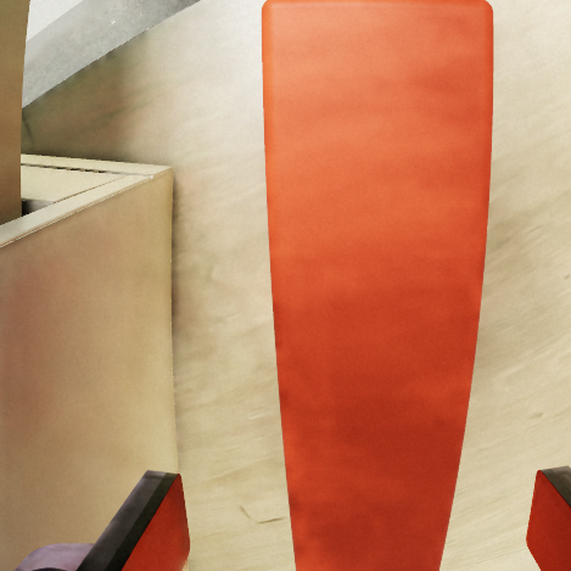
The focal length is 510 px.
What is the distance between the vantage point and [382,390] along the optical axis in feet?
0.38

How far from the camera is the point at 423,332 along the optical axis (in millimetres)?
109

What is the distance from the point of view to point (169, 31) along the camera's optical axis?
11.45 inches

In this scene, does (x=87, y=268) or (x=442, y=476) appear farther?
(x=87, y=268)

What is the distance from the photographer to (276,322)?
112mm

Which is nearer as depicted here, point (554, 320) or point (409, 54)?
point (409, 54)

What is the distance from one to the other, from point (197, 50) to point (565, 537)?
1.014ft

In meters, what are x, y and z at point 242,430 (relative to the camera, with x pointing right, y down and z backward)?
(-0.034, 0.112, -0.386)

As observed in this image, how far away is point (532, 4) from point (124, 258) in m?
0.29

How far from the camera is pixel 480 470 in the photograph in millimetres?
382

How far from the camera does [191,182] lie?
1.060 ft

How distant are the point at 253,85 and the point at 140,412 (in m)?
0.21

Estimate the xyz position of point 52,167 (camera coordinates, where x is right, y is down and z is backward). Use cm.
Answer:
(-14.5, -6.8, -28.9)

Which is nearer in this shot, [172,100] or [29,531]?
[29,531]

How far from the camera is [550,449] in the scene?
37.1 cm

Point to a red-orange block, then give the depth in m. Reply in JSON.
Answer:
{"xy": [357, 457], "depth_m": 0.124}

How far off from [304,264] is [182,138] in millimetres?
238

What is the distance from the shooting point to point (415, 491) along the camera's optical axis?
5.05 inches
